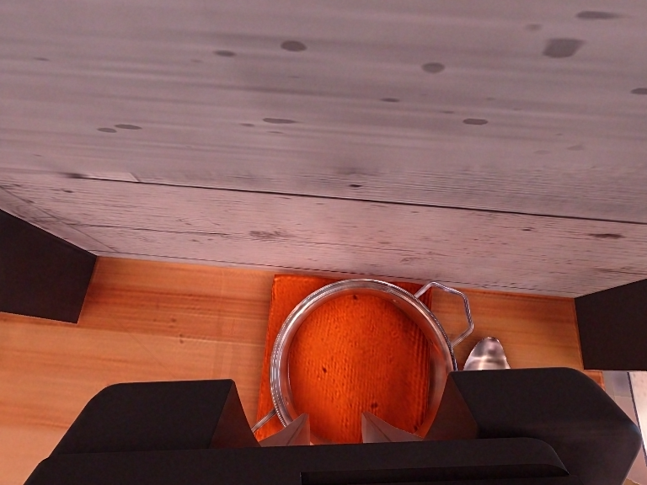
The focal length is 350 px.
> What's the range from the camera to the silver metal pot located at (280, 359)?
190mm from the camera.
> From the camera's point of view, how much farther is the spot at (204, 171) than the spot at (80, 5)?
53mm farther.
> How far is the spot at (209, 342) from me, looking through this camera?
224mm from the camera.
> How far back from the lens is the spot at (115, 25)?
The camera is 66mm from the spot at (115, 25).
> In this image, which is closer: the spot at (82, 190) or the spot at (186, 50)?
The spot at (186, 50) is closest.
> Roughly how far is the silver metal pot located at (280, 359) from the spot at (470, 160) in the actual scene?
It's about 142mm.
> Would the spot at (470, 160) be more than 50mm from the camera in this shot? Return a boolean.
true
